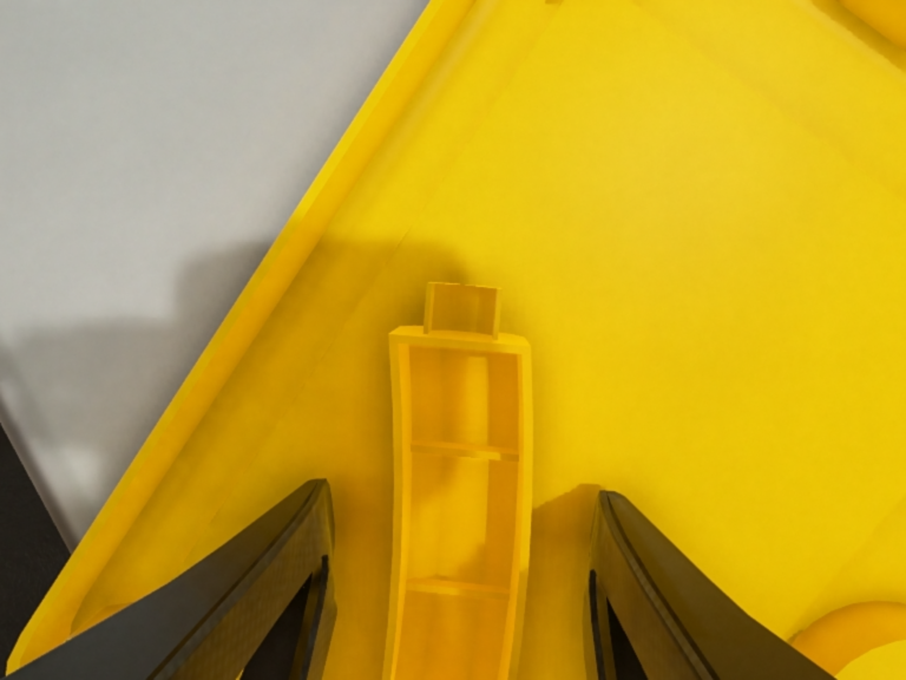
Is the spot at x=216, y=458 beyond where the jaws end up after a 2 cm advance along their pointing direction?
no
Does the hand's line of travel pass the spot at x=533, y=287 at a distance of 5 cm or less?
yes
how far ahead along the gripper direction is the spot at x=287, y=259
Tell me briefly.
The spot at x=287, y=259 is 1.3 cm ahead.
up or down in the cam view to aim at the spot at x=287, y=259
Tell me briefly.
Move the hand up.
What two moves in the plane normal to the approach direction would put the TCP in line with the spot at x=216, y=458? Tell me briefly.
Just 4.3 cm left and 0.4 cm up.
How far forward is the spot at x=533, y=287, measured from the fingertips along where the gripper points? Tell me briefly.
I'd say 1.8 cm.
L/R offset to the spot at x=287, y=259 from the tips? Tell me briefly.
Maybe 2.7 cm left.
